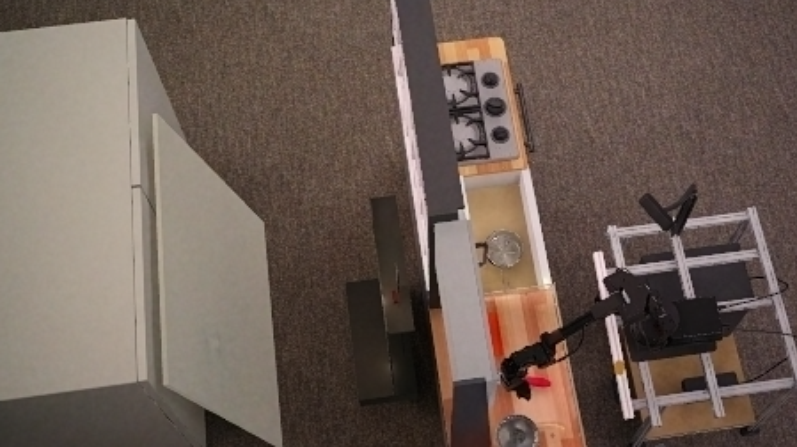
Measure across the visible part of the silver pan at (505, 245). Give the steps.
Real size ≈ 9.6 cm
Edges: (490, 234), (518, 262)
Size in pixels = √((518 − 490)² + (262 − 234)²) = 40 px
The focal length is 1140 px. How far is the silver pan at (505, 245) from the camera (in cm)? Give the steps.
Depth = focal length × real size ÷ size in pixels = 1140 × 9.6 ÷ 40 = 273.6 cm
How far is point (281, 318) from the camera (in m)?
3.139
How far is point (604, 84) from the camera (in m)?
3.478
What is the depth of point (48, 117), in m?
2.581
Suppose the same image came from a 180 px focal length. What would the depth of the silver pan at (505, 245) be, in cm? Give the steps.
Depth = focal length × real size ÷ size in pixels = 180 × 9.6 ÷ 40 = 43.2 cm
